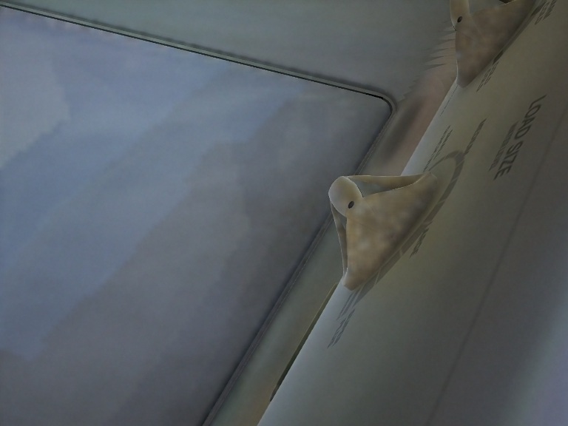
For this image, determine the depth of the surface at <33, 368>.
roughly 43.0 cm
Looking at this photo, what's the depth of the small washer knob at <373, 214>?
roughly 31.9 cm
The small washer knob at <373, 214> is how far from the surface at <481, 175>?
roughly 3.4 cm
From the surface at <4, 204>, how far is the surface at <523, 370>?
roughly 31.8 cm
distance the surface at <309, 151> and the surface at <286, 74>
roughly 6.2 cm
